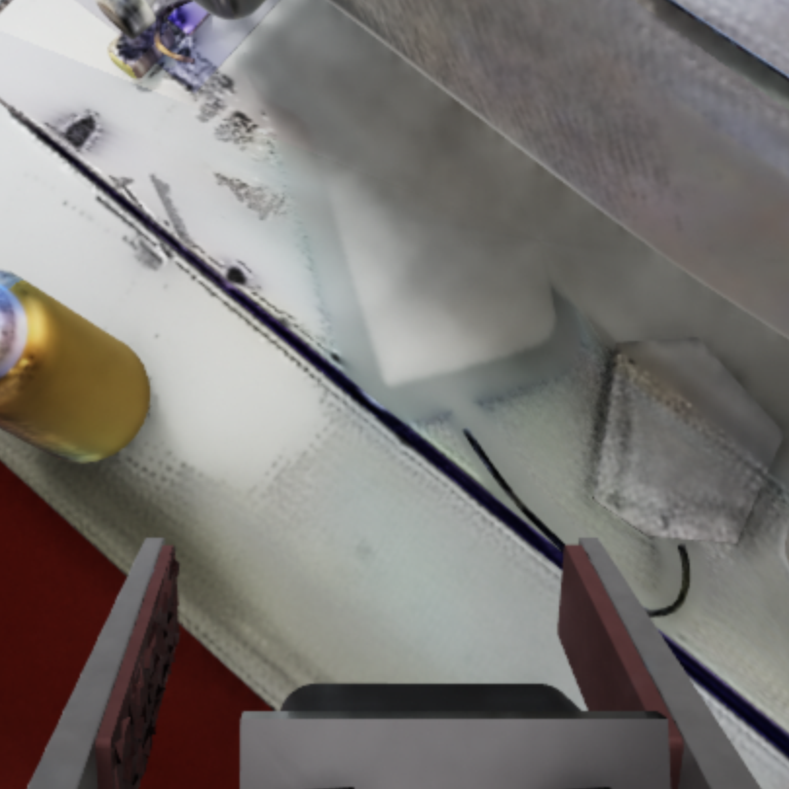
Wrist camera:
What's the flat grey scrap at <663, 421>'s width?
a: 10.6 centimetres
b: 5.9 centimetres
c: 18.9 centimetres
b
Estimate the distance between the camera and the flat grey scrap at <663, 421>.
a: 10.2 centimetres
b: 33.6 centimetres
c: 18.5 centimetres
b
